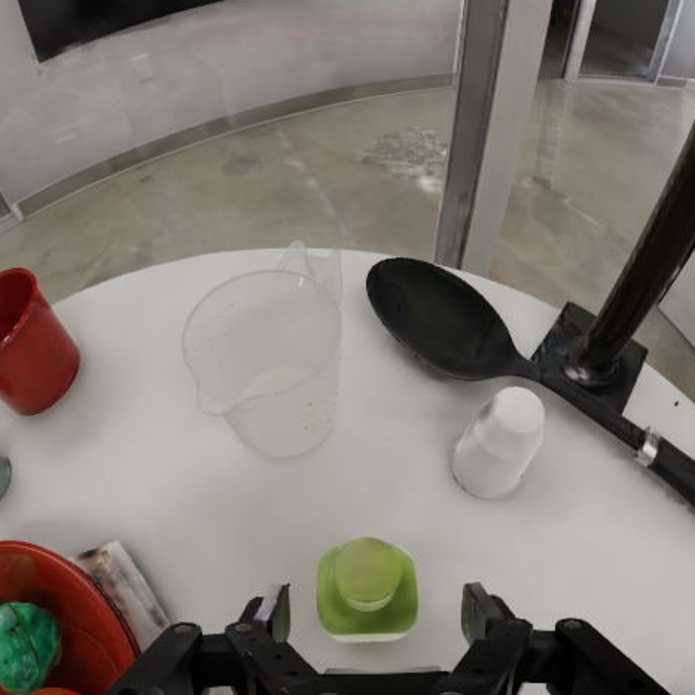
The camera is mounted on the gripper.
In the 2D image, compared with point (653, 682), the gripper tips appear higher.
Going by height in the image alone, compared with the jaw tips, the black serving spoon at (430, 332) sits higher.
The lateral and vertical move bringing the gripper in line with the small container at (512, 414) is 2.7 in to the right and 3.0 in up.
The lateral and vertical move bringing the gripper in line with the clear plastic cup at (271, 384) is 2.6 in to the left and 3.7 in up.
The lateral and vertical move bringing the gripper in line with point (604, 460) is 6.2 in to the right and 1.8 in up.
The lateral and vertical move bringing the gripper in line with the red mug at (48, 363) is 9.0 in to the left and 4.4 in up.
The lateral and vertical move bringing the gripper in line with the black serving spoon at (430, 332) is 1.7 in to the right and 5.2 in up.
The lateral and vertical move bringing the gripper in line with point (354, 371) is 0.4 in to the left and 4.1 in up.
